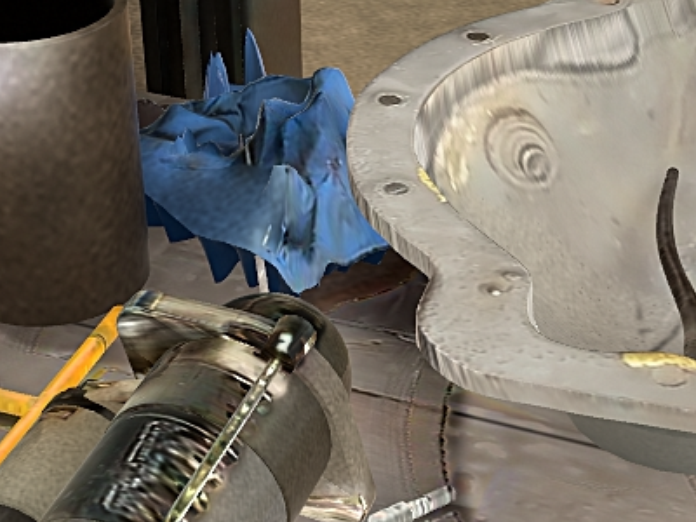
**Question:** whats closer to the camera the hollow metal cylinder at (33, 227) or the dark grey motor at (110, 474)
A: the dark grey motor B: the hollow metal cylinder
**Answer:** A: the dark grey motor

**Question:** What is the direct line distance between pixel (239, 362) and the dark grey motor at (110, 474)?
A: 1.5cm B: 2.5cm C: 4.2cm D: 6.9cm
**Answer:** D: 6.9cm

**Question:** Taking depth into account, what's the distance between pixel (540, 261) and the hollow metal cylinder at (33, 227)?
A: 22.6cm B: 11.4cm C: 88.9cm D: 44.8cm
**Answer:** A: 22.6cm

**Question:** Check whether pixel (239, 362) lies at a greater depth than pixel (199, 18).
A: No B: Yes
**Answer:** A: No

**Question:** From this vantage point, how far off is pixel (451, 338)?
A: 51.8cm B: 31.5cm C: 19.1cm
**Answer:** A: 51.8cm

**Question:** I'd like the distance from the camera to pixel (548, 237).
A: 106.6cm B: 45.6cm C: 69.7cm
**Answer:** C: 69.7cm

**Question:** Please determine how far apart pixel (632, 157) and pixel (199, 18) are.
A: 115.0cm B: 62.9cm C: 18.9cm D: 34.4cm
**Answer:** B: 62.9cm

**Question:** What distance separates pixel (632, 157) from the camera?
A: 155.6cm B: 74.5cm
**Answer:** B: 74.5cm

